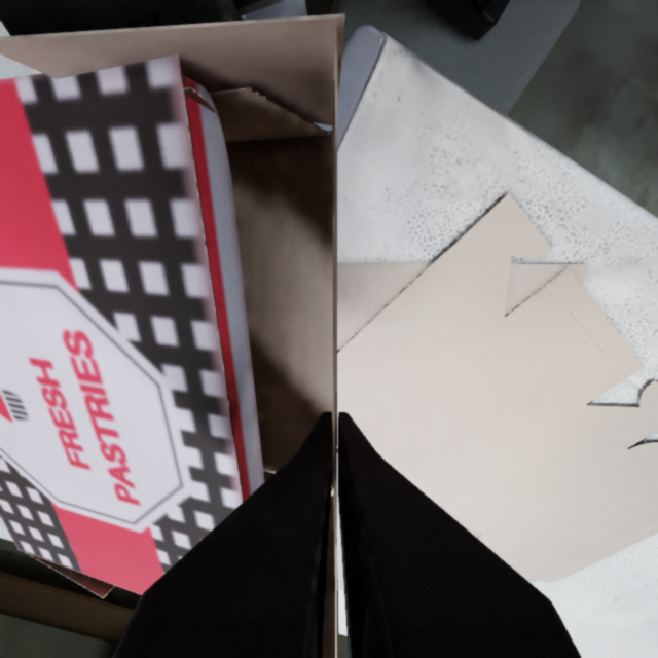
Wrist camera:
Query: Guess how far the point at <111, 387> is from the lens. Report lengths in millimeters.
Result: Roughly 94 mm
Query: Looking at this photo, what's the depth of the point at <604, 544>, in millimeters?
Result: Roughly 387 mm
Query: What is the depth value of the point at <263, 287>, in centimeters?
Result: Roughly 15.4 cm
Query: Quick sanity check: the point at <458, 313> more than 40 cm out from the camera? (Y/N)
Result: N
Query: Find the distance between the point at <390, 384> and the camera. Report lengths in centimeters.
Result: Roughly 29.6 cm
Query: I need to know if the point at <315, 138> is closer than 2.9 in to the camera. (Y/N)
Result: N
